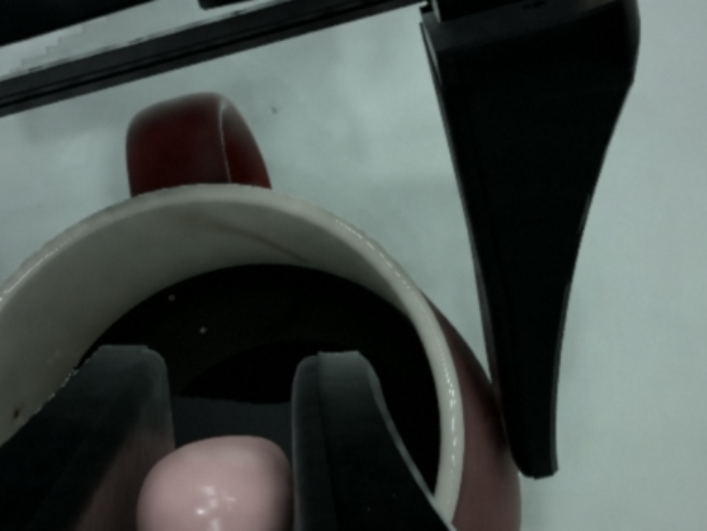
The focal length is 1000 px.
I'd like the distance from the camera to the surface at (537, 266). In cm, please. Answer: 13.3 cm
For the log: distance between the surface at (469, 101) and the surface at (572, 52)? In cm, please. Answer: 1.2 cm
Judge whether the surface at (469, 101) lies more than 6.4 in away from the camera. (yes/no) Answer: no
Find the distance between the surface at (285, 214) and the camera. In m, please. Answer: 0.148 m
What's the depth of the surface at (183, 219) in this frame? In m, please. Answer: 0.156 m
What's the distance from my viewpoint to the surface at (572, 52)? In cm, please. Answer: 11.2 cm
